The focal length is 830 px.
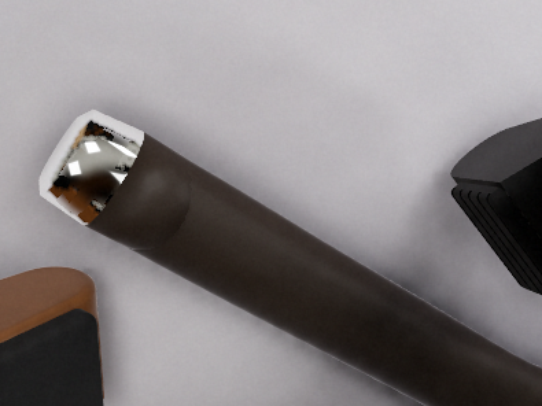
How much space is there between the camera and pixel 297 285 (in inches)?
5.71

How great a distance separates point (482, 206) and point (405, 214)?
34 millimetres

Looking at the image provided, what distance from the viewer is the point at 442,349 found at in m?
0.158

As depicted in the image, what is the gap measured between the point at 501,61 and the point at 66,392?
92 millimetres

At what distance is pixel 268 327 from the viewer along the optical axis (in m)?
0.163

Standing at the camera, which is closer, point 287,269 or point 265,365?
point 287,269

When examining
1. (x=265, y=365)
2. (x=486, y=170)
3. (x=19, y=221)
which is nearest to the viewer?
(x=486, y=170)

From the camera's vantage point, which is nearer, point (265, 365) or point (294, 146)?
point (294, 146)

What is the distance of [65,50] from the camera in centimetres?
13.4

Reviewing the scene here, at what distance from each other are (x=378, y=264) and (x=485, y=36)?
0.047m

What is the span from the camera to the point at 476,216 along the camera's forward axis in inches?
5.05

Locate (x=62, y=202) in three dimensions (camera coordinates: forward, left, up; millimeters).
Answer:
(133, 34, 0)

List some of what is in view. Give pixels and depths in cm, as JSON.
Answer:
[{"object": "dark brown comb", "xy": [151, 202], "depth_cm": 13.3}]

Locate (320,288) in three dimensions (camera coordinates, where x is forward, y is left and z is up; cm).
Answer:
(14.7, -0.9, -1.5)

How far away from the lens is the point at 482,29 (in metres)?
0.142

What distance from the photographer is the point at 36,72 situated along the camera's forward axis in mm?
135

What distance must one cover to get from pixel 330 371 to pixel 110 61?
0.078 m

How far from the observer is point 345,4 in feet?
0.449
